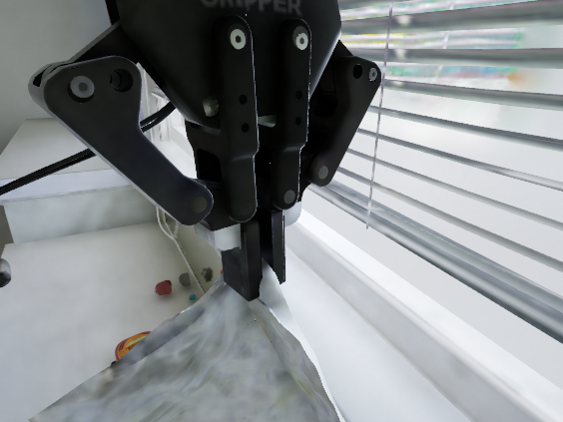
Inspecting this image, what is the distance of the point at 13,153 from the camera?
4.385ft

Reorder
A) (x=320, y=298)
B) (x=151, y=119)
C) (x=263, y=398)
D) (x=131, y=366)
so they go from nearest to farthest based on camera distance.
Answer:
(x=131, y=366) < (x=263, y=398) < (x=151, y=119) < (x=320, y=298)

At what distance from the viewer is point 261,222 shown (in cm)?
15.9

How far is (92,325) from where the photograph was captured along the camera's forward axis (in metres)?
0.82

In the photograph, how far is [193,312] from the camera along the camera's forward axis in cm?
18.0

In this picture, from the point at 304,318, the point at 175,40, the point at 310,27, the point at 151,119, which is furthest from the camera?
the point at 304,318

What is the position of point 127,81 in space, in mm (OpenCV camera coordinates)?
(-42, -35, 104)

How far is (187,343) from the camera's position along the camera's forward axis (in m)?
0.18

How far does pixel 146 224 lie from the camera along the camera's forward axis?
130.6 cm

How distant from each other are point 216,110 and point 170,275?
0.95 metres

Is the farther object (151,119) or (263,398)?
(151,119)

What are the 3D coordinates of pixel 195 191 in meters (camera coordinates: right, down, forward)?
(-0.028, -0.007, 0.124)

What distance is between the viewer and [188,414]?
0.723 ft

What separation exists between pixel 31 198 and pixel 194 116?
1.22m

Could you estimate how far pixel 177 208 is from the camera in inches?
4.78

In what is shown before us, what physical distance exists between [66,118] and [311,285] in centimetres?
39.0

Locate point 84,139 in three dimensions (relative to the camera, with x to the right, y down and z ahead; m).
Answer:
(-0.051, -0.019, 0.100)

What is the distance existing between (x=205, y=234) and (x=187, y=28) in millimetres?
71

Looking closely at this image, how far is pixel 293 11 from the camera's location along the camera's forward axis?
129mm

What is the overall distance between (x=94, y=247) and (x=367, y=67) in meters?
1.17

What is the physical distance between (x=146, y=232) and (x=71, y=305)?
0.39 meters

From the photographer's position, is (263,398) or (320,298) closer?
(263,398)

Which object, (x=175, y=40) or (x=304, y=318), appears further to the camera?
(x=304, y=318)
